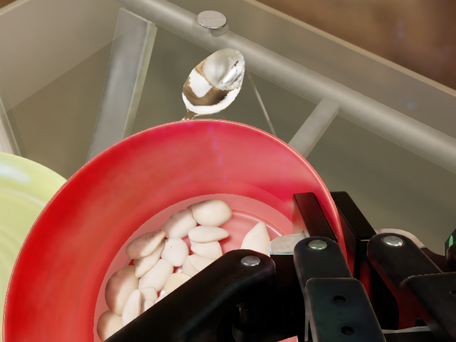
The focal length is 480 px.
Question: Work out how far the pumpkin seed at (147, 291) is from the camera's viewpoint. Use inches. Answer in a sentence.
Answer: The camera sees the pumpkin seed at (147, 291) at a depth of 7.9 in.

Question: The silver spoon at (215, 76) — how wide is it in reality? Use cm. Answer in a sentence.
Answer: Side to side, the width of the silver spoon at (215, 76) is about 4.5 cm.

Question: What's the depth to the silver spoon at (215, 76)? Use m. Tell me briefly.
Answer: The depth of the silver spoon at (215, 76) is 0.387 m.

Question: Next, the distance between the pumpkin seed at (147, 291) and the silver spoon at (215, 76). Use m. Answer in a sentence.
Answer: The estimated distance from the silver spoon at (215, 76) to the pumpkin seed at (147, 291) is 0.227 m.

